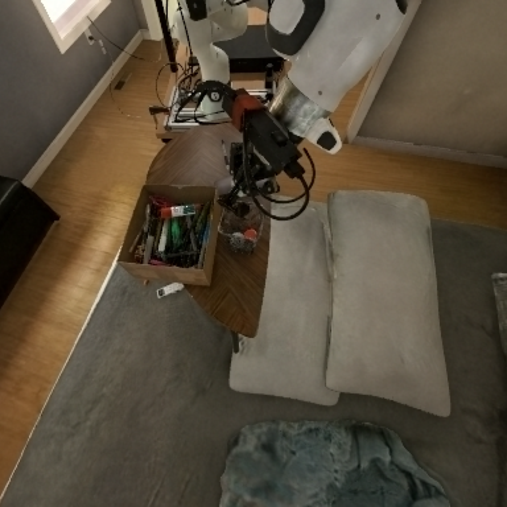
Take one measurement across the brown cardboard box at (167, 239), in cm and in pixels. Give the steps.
Actual size ≈ 25.5 cm
Opposite edges: (164, 281), (173, 184)
Apparent size = √((173 − 164)² + (281 − 184)²) = 97 px
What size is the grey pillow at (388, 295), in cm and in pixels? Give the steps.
Actual size ≈ 71.6 cm
Opposite edges: (387, 399), (390, 191)
Apparent size = √((390 − 387)² + (399 − 191)²) = 208 px
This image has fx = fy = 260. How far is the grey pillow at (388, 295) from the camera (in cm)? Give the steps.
Depth = focal length × actual size ÷ apparent size = 260 × 71.6 ÷ 208 = 89.5 cm
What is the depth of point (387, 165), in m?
1.974
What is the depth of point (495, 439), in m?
0.819
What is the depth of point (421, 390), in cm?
77.2
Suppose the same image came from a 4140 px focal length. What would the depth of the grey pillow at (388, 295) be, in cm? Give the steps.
Depth = focal length × actual size ÷ apparent size = 4140 × 71.6 ÷ 208 = 1425.1 cm
